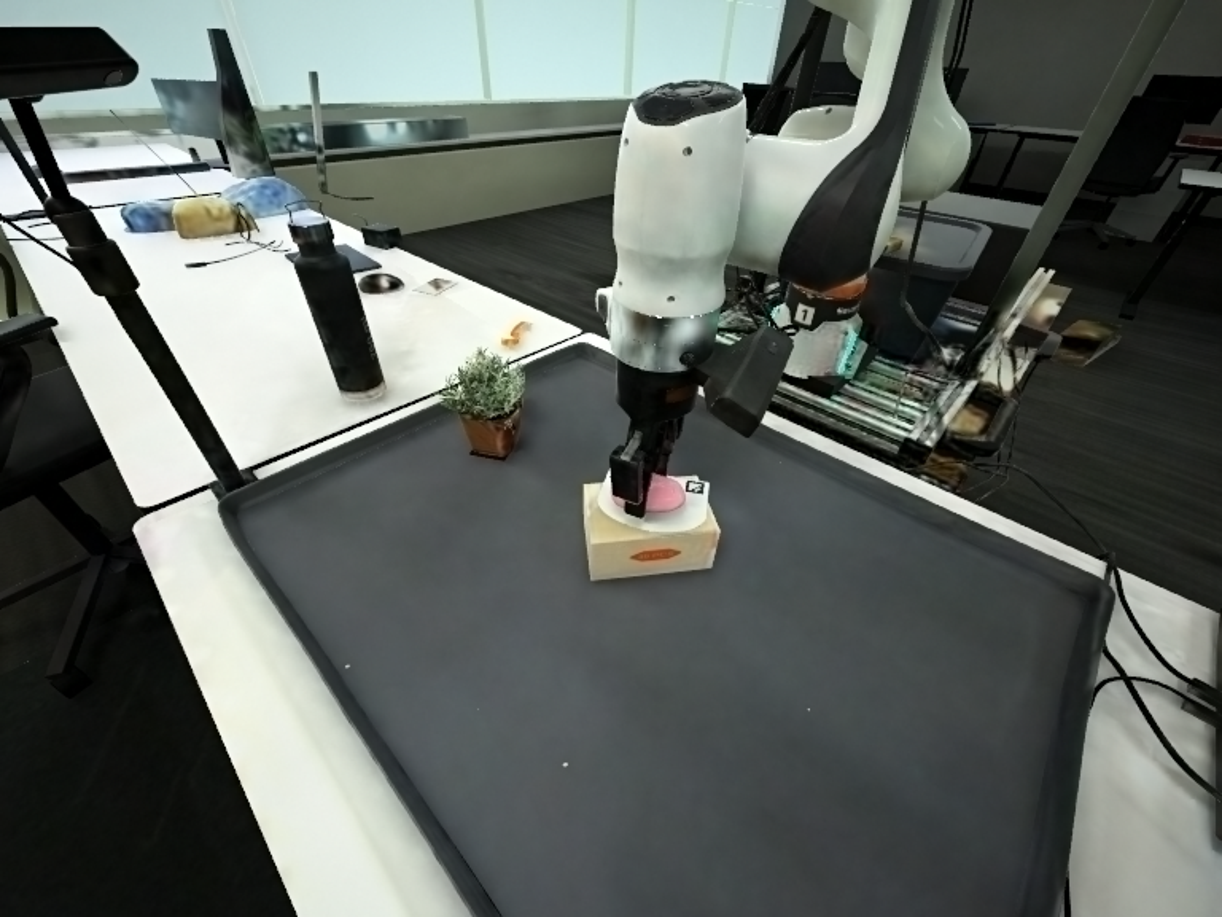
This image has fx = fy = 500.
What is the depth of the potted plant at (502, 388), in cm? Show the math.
Physical size ~ 12.1 cm
Opposite edges: (464, 432), (524, 364)
Apparent size = sqrt((524 - 464)**2 + (432 - 364)**2) = 91 px
Depth = focal length * physical size / apparent size = 500 * 12.1 / 91 = 66.5 cm
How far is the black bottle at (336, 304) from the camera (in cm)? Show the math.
Physical size ~ 23.5 cm
Opposite edges: (315, 245), (371, 399)
Apparent size = sqrt((371 - 315)**2 + (399 - 245)**2) = 164 px
Depth = focal length * physical size / apparent size = 500 * 23.5 / 164 = 71.6 cm
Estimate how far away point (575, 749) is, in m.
0.404
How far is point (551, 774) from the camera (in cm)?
38.9
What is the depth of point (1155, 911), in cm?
33.8
